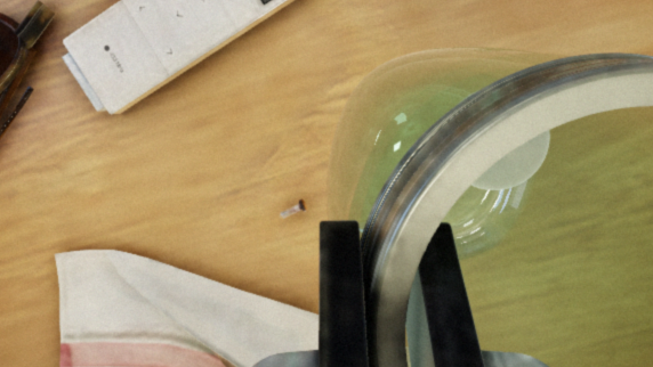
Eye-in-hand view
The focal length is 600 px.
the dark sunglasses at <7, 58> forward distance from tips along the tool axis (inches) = 7.6
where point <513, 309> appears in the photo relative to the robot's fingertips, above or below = below
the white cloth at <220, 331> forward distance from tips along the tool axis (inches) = 4.2
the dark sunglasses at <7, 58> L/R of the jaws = left
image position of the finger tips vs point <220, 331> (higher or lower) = higher
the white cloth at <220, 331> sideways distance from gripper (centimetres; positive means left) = +6.4
